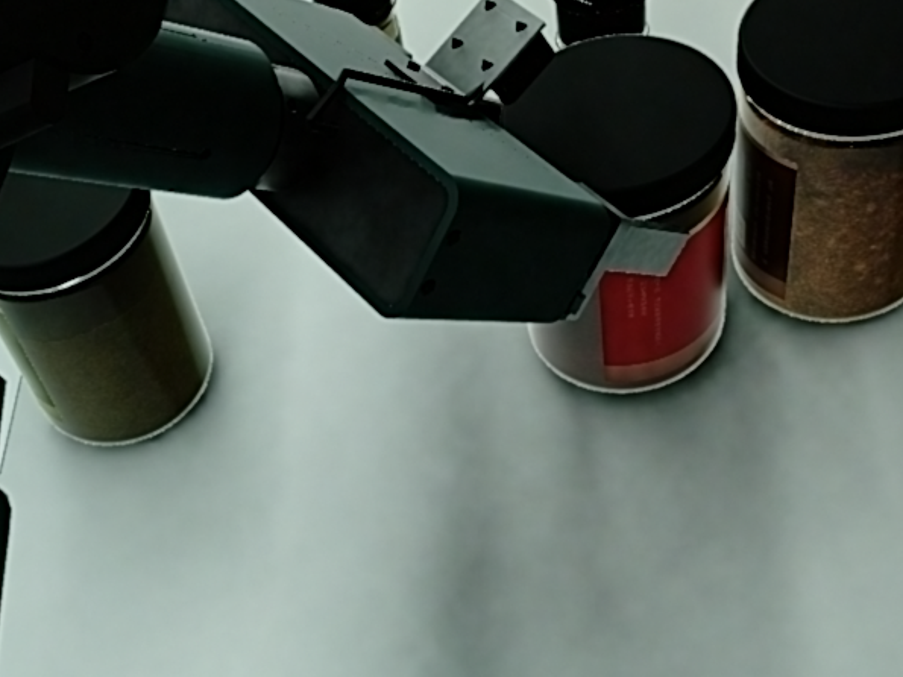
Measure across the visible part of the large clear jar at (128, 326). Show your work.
Actual span: about 8.0 cm
Edges: (24, 379), (192, 295)
Span in pixels = sqrt((192 - 24)^2 + (379 - 295)^2) = 188 px
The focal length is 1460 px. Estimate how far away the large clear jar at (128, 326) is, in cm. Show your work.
Depth = focal length * actual span / span in pixels = 1460 * 8.0 / 188 = 62.1 cm
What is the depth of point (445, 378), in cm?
63.5
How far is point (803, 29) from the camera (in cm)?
53.8
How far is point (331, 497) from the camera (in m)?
0.61
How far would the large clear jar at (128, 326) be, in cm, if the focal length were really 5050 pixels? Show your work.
Depth = focal length * actual span / span in pixels = 5050 * 8.0 / 188 = 214.9 cm
